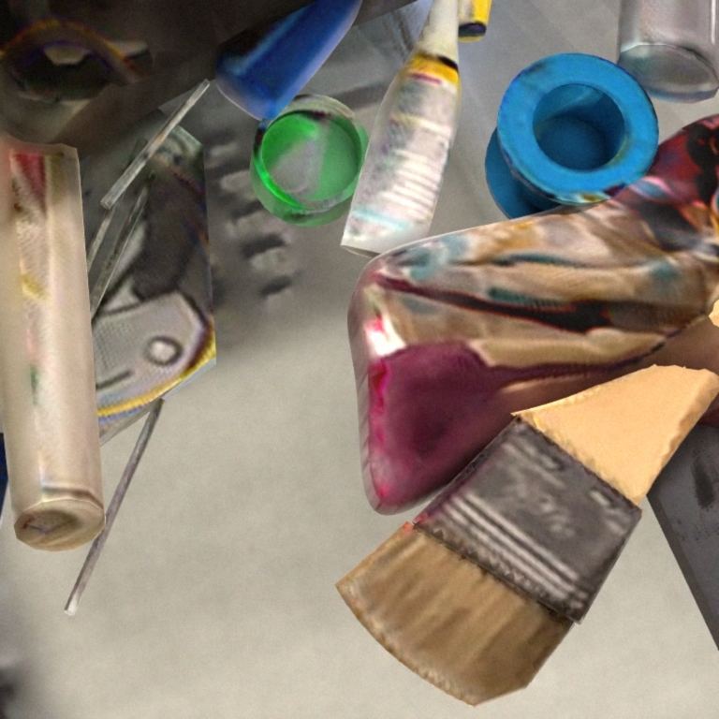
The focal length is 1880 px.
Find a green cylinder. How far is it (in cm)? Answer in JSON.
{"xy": [315, 154], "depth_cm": 48.2}
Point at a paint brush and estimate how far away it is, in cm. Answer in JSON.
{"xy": [490, 614], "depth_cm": 43.1}
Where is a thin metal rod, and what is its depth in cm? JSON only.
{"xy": [115, 502], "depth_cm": 43.9}
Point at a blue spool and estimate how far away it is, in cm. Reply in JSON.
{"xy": [555, 148], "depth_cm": 48.5}
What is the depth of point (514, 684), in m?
0.427
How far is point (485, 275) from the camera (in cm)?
45.5
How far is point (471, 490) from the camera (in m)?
0.440
